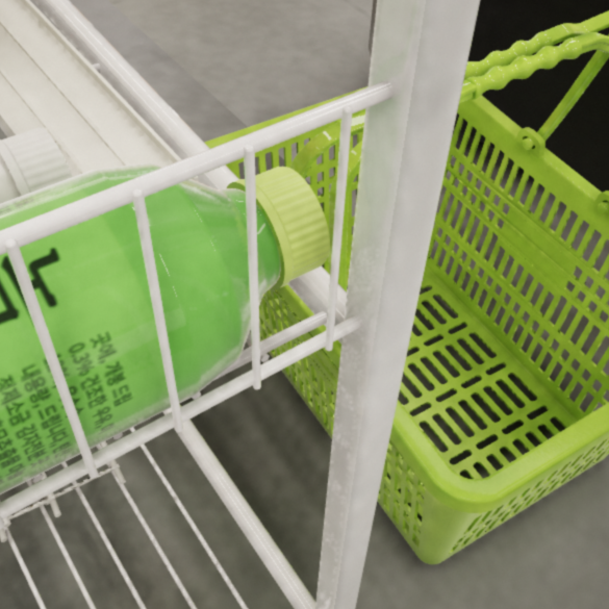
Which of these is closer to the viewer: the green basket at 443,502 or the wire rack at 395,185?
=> wire rack
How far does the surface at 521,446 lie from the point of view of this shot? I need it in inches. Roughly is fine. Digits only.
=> 26
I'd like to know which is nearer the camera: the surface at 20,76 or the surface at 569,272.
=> surface at 20,76
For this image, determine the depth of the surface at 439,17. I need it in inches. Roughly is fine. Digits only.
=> 6
